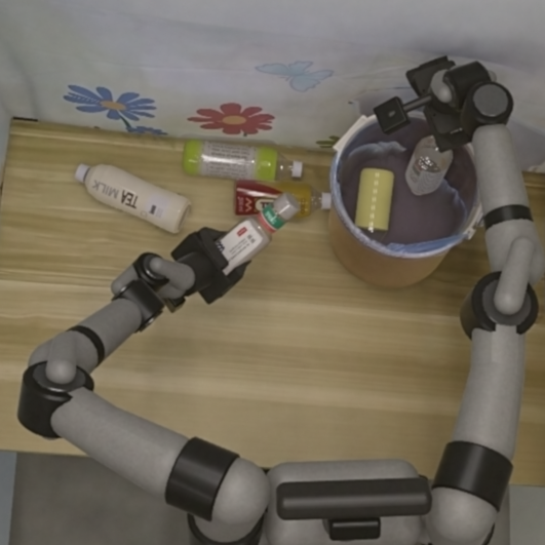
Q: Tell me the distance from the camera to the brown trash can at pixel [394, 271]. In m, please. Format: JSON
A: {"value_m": 2.06}
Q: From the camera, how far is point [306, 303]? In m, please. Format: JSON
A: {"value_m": 2.19}
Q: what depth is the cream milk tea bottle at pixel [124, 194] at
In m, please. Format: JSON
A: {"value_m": 2.17}
